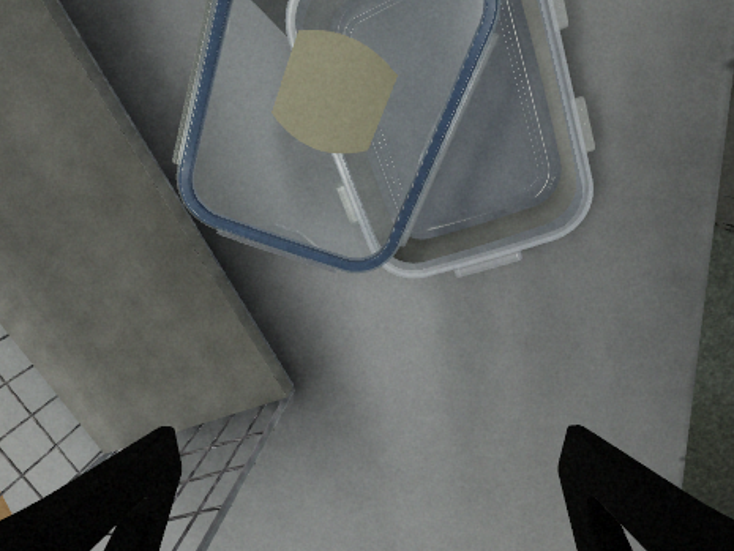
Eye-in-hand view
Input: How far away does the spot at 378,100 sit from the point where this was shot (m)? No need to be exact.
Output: Maybe 0.17 m.
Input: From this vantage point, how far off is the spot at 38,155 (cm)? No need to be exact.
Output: The camera is 25 cm from the spot at 38,155.
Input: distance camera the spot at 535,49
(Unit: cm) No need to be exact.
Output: Close to 19 cm.
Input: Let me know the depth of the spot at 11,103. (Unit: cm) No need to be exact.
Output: 24 cm or so.
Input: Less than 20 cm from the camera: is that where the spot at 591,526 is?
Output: Yes
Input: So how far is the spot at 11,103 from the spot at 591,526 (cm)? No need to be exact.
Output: About 29 cm.
